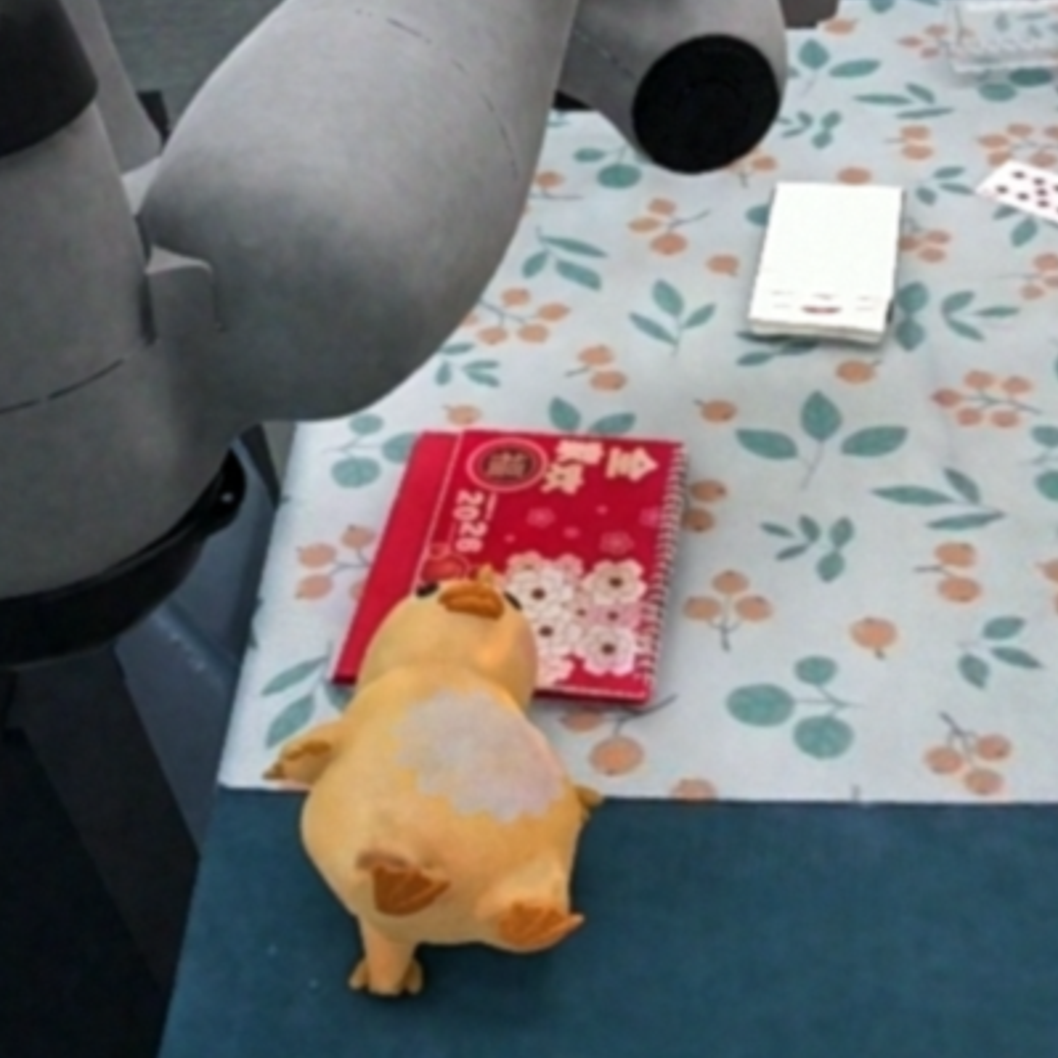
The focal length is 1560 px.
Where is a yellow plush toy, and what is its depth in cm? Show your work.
Location: (449, 844)
Edge pixels: (305, 841), (548, 740)
Span in the image = sqrt((548 - 305)^2 + (841 - 740)^2) = 263 px
Real span: about 12.0 cm
Distance from the camera = focal length * real span / span in the image = 1560 * 12.0 / 263 = 71.2 cm
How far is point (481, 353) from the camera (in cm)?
105.5
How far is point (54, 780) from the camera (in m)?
0.890
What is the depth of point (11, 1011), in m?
1.062
